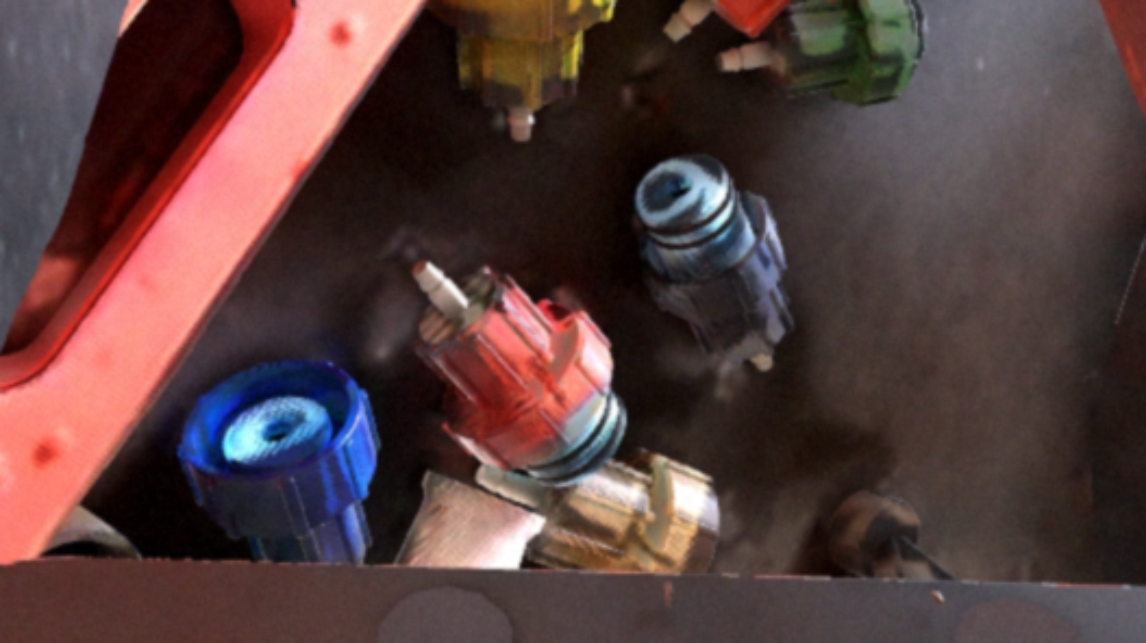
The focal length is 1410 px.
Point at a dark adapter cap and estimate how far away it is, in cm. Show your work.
Location: (699, 257)
Opposite edges: (641, 272), (782, 256)
Span in the image = √((782 - 641)² + (272 - 256)²) = 142 px
Physical span ≈ 4.7 cm
Depth = focal length · physical span / span in the image = 1410 · 4.7 / 142 = 46.7 cm
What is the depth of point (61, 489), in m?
0.337
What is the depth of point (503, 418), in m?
0.422
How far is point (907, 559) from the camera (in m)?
0.559
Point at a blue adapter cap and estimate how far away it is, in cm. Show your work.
Location: (303, 492)
Opposite edges: (180, 457), (375, 464)
Span in the image = √((375 - 180)² + (464 - 457)²) = 195 px
Physical span ≈ 5.3 cm
Depth = focal length · physical span / span in the image = 1410 · 5.3 / 195 = 38.3 cm
